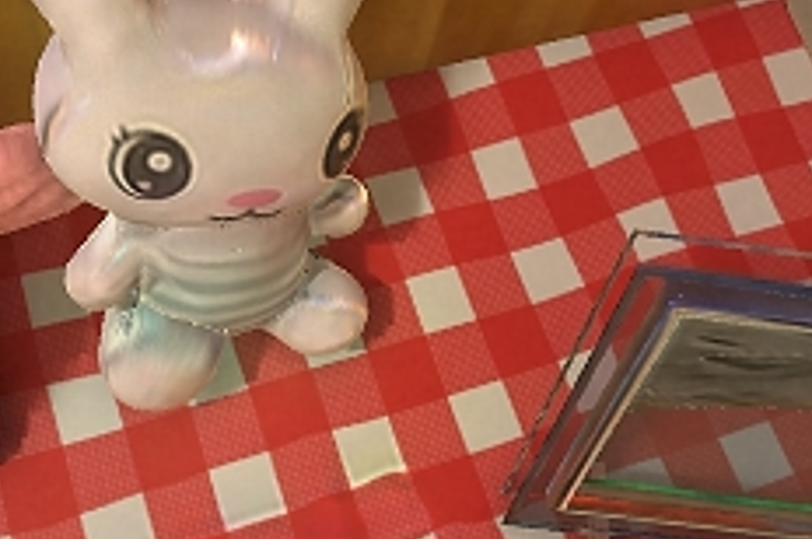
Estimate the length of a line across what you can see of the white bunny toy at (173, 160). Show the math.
Physical size ≈ 10.4 cm
Edge pixels: (53, 168), (356, 148)
Size in the image = √((356 - 53)² + (168 - 148)²) = 304 px
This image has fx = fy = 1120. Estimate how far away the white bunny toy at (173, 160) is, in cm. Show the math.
Distance = focal length · physical size / size in the image = 1120 · 10.4 / 304 = 38.3 cm
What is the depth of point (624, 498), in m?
0.427
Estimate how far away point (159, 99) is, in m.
0.353
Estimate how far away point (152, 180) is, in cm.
36.4
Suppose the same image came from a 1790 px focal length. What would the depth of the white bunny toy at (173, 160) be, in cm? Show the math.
Distance = focal length · physical size / size in the image = 1790 · 10.4 / 304 = 61.2 cm
